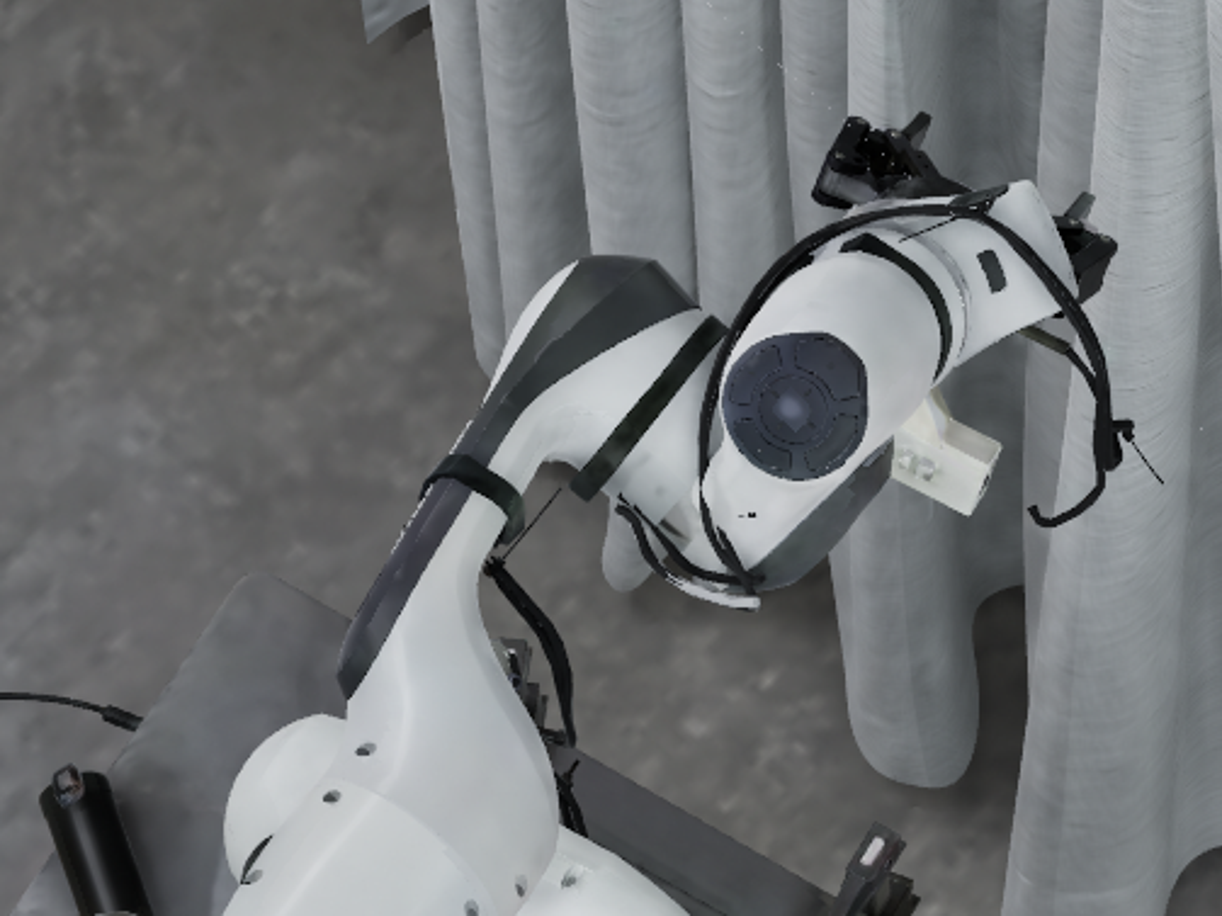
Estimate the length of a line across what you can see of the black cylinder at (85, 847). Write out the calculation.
Actual span ≈ 4.0 cm
Opposite edges: (58, 857), (126, 834)
Span in pixels = √((126 − 58)² + (857 − 834)²) = 72 px
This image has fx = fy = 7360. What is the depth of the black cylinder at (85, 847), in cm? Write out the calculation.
Depth = focal length × actual span / span in pixels = 7360 × 4.0 / 72 = 408.9 cm
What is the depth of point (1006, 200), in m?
3.503
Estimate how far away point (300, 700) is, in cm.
415.8
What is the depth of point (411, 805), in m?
3.351
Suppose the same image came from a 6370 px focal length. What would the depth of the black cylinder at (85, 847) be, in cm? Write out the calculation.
Depth = focal length × actual span / span in pixels = 6370 × 4.0 / 72 = 353.9 cm
